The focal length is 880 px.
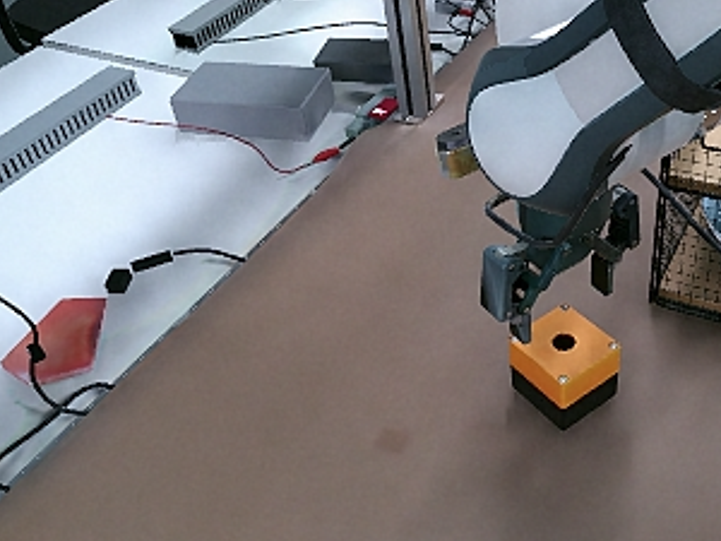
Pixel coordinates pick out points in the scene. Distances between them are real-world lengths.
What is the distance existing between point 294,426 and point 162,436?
12.3cm

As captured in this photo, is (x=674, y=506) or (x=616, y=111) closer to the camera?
(x=616, y=111)

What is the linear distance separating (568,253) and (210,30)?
0.997m

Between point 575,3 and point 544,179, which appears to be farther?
point 575,3

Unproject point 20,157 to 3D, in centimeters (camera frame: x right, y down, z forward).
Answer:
(-45.0, -15.3, 126.0)

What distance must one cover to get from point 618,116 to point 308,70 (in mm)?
927

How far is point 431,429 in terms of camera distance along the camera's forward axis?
2.649 feet

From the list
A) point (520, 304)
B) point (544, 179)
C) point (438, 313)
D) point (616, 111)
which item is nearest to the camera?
point (616, 111)

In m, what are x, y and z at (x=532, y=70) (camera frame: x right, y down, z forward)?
(0.085, -0.099, 0.426)

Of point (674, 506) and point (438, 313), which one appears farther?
point (438, 313)

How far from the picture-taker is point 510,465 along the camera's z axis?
2.501 ft

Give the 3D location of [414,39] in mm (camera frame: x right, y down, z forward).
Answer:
(71, -299, 1135)

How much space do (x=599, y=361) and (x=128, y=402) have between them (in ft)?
1.493

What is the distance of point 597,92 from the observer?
0.399 metres

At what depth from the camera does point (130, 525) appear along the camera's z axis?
2.577 ft

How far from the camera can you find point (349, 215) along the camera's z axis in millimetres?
1074

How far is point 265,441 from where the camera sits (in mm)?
830

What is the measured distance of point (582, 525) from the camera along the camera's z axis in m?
0.706

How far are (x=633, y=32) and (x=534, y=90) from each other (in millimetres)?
72

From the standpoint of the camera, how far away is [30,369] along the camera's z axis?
3.018 ft

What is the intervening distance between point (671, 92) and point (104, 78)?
3.770 feet

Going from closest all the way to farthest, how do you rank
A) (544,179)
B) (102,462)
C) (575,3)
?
(544,179), (575,3), (102,462)

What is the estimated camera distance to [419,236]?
102.3 centimetres
